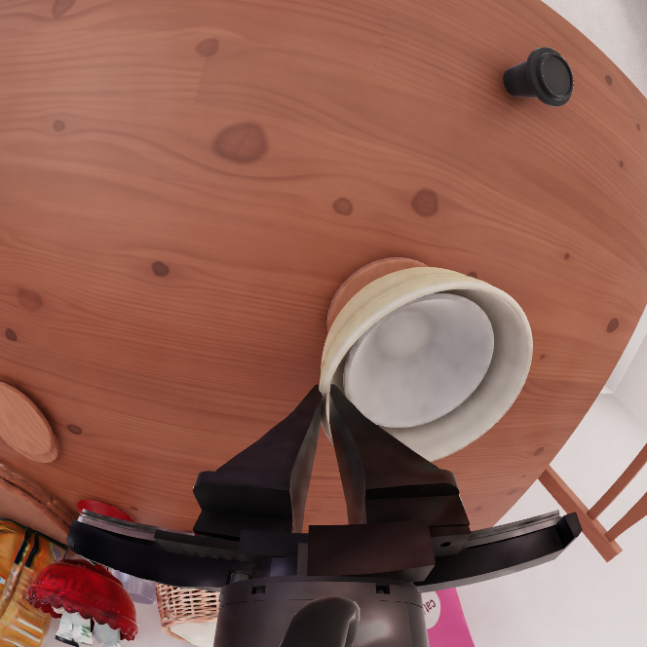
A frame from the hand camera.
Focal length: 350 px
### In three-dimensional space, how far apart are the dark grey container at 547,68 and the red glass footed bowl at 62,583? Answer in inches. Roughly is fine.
21 inches

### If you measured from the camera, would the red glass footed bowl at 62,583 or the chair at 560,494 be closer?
The red glass footed bowl

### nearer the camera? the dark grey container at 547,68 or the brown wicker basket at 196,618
The dark grey container

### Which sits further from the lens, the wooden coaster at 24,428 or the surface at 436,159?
The wooden coaster at 24,428

